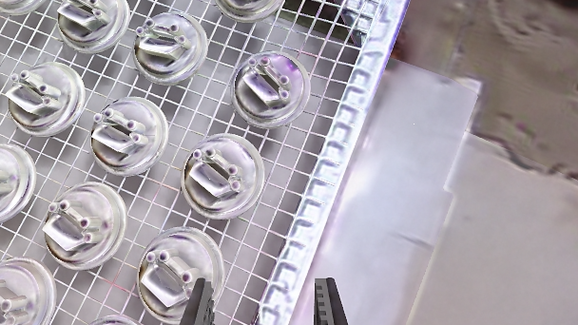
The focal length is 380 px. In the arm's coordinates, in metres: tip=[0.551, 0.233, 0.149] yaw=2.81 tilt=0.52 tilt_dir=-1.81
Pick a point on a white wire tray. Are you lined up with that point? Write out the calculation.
White wire tray: at (298, 247)
Going straight down, the gripper lands at: (281, 261)
Offset right in the picture ≈ 0.014 m
Offset up in the picture ≈ 0.010 m
Picture right, in the arm's axes = (cos(yaw), sin(yaw)) = (cos(2.81), sin(2.81)) = (-0.946, 0.326)
Picture up, in the arm's axes = (-sin(yaw), cos(yaw)) = (-0.326, -0.946)
Move = offset right · picture right + offset up · picture up = 0.014 · (-0.946, 0.326) + 0.010 · (-0.326, -0.946) = (-0.017, -0.005) m
Goal = tip + move = (0.551, 0.233) + (-0.017, -0.005) = (0.534, 0.228) m
Length of the move = √((-0.017)² + (-0.005)²) = 0.018 m
Lined up (within 0.02 m)? 0.018 < 0.02, so yes
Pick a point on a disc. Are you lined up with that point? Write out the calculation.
Disc: at (100, 209)
Going straight down, the gripper lands at: (281, 261)
Offset right in the picture ≈ -0.140 m
Offset up in the picture ≈ 0.037 m
Picture right, in the arm's axes = (cos(yaw), sin(yaw)) = (cos(2.81), sin(2.81)) = (-0.946, 0.326)
Picture up, in the arm's axes = (-sin(yaw), cos(yaw)) = (-0.326, -0.946)
Move = offset right · picture right + offset up · picture up = -0.140 · (-0.946, 0.326) + 0.037 · (-0.326, -0.946) = (0.120, -0.081) m
Goal = tip + move = (0.551, 0.233) + (0.120, -0.081) = (0.671, 0.152) m
Length of the move = √(0.120² + (-0.081)²) = 0.145 m
Lined up (within 0.02 m)? 0.145 ≥ 0.02, so no
